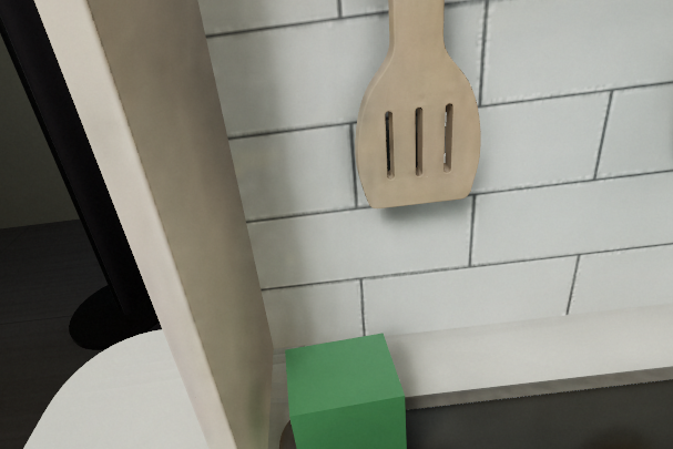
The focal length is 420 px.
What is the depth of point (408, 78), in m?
0.131
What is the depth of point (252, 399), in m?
0.149
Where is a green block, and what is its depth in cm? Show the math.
Location: (333, 377)
Endpoints: (290, 418), (404, 398)
Span in pixels = √((404 − 290)² + (418 − 398)²) = 116 px
True span ≈ 3.7 cm
Depth = focal length × true span ÷ span in pixels = 420 × 3.7 ÷ 116 = 13.4 cm
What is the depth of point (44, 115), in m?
0.839
